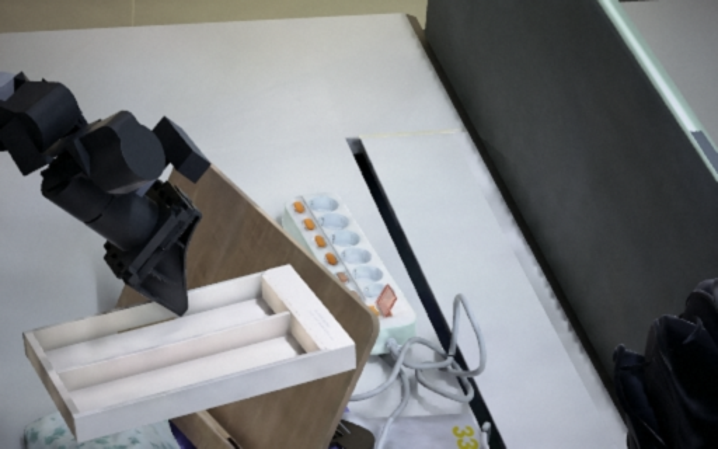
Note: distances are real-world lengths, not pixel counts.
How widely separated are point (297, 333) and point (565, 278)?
2.530ft

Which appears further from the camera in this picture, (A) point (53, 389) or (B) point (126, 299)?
(B) point (126, 299)

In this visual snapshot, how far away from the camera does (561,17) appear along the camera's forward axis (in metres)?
3.260

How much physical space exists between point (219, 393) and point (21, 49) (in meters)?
1.296

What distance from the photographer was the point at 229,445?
2937mm

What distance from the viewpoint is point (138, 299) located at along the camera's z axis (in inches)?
122.40

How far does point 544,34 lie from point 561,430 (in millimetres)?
527

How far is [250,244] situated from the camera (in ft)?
9.736

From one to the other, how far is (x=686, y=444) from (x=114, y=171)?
1.930 feet

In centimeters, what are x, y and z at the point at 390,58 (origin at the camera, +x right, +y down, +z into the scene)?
(4.4, -23.3, 378.7)

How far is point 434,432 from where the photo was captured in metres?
3.064

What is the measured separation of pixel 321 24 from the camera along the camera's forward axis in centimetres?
385.3

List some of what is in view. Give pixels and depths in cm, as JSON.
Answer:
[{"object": "white cable", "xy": [401, 407], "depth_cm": 307.7}]

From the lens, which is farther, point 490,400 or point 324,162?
point 324,162

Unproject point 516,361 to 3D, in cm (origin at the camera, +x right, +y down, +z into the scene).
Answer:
(18.7, 16.2, 319.8)

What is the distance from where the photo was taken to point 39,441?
2966 millimetres

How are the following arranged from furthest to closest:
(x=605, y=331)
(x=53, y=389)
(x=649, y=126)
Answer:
(x=605, y=331)
(x=649, y=126)
(x=53, y=389)

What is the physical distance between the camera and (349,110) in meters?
3.658
